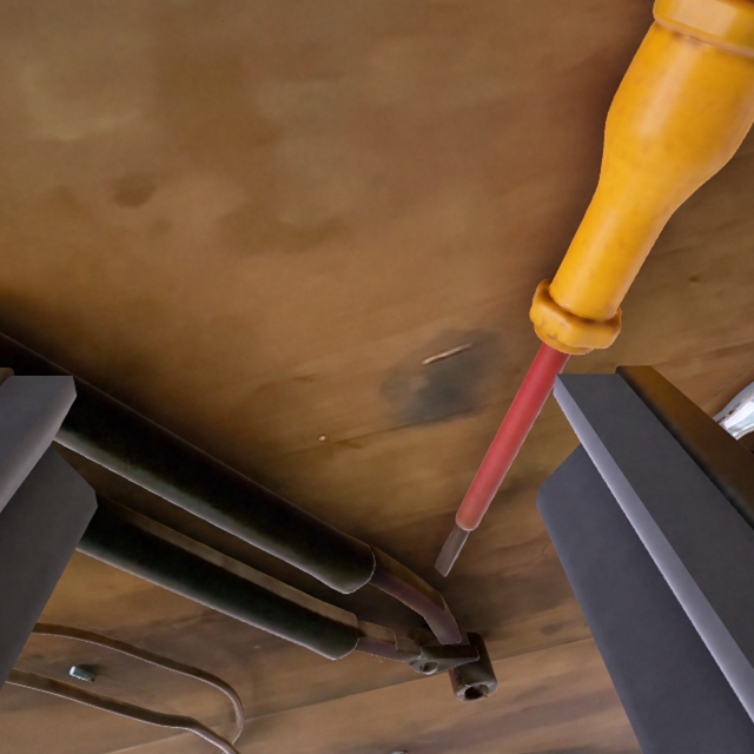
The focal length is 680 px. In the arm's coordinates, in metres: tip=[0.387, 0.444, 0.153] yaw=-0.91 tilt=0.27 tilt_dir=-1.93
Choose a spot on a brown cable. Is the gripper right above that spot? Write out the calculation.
Brown cable: at (164, 719)
Where the gripper would land: (272, 160)
Offset right in the image ~ -0.054 m
Offset up in the image ~ -0.191 m
Image right, in the arm's axes = (cos(yaw), sin(yaw)) = (cos(-0.91), sin(-0.91)) = (0.614, -0.790)
Image up, in the arm's axes = (-sin(yaw), cos(yaw)) = (0.790, 0.614)
Move = offset right * image right + offset up * image up = -0.054 * (0.614, -0.790) + (-0.191) * (0.790, 0.614) = (-0.184, -0.075) m
New position = tip + move = (0.387, 0.444) + (-0.184, -0.075) = (0.203, 0.369) m
Length of the move = sqrt((-0.184)**2 + (-0.075)**2) = 0.199 m
Lined up (within 0.02 m)? 0.199 >= 0.02, so no
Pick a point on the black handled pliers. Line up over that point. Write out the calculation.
Black handled pliers: at (223, 489)
Where the gripper would land: (272, 160)
Offset right in the image ~ -0.023 m
Offset up in the image ~ -0.098 m
Image right, in the arm's axes = (cos(yaw), sin(yaw)) = (cos(-0.91), sin(-0.91)) = (0.614, -0.790)
Image up, in the arm's axes = (-sin(yaw), cos(yaw)) = (0.790, 0.614)
Move = offset right * image right + offset up * image up = -0.023 * (0.614, -0.790) + (-0.098) * (0.790, 0.614) = (-0.092, -0.042) m
New position = tip + move = (0.387, 0.444) + (-0.092, -0.042) = (0.295, 0.402) m
Length of the move = sqrt((-0.092)**2 + (-0.042)**2) = 0.101 m
Lined up to begin with (within 0.02 m)? 0.101 >= 0.02, so no
